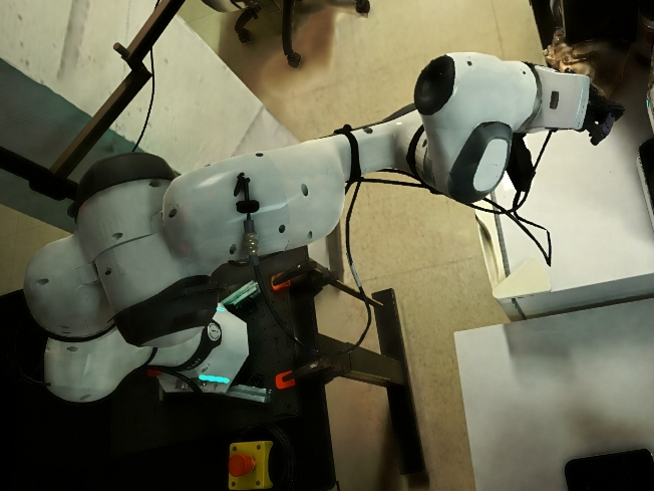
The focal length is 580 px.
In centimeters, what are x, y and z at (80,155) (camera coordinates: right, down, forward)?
(-42.7, -15.8, 107.3)

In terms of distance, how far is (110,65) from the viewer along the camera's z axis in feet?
4.33

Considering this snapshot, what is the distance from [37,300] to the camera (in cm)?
65.9

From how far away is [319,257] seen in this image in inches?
84.56

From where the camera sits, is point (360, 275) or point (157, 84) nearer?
point (157, 84)

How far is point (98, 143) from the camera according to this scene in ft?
4.35

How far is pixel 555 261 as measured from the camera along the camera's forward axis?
1068mm

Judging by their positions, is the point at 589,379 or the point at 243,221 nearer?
the point at 243,221

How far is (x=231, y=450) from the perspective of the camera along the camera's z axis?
1.11 m

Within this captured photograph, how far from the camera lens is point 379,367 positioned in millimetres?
1695

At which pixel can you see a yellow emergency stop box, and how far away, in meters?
(243, 457), 1.048 meters

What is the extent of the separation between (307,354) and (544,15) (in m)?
1.67

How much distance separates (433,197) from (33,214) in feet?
4.20

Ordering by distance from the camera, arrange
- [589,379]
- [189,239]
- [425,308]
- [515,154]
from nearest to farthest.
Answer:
[189,239] < [515,154] < [589,379] < [425,308]

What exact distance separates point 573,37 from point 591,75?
0.10 meters

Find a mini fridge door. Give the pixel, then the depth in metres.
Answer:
(496, 236), 1.135 metres

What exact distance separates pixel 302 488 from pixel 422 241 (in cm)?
118.0

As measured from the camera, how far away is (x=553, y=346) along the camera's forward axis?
3.755 ft

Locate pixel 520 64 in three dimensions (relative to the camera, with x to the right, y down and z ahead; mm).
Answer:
(239, -223, 698)
